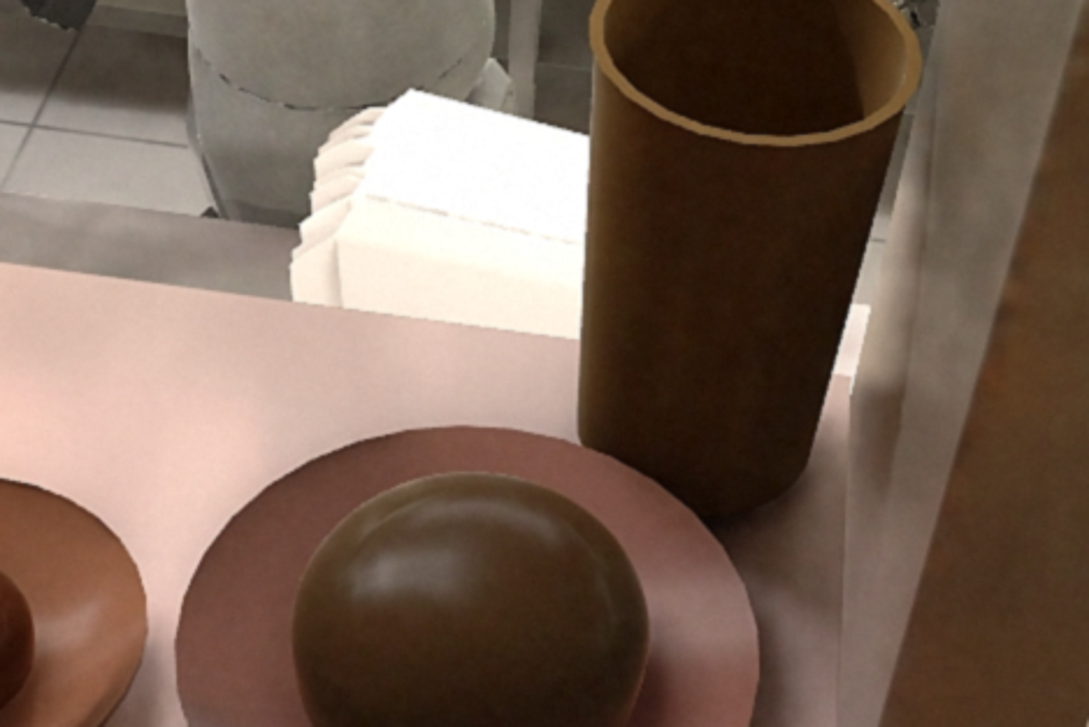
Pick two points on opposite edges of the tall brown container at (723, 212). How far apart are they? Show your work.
Physical size ≈ 8.5 cm
Edges: (587, 188), (860, 267)
Size in the image = sqrt((860 - 587)^2 + (267 - 188)^2) = 284 px
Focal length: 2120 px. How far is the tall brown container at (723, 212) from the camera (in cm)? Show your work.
Distance from the camera = focal length * physical size / size in the image = 2120 * 8.5 / 284 = 63.5 cm
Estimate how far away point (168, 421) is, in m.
0.70
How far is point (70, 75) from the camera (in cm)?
300.2
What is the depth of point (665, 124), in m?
0.58
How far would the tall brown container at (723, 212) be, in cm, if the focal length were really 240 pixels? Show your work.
Distance from the camera = focal length * physical size / size in the image = 240 * 8.5 / 284 = 7.2 cm
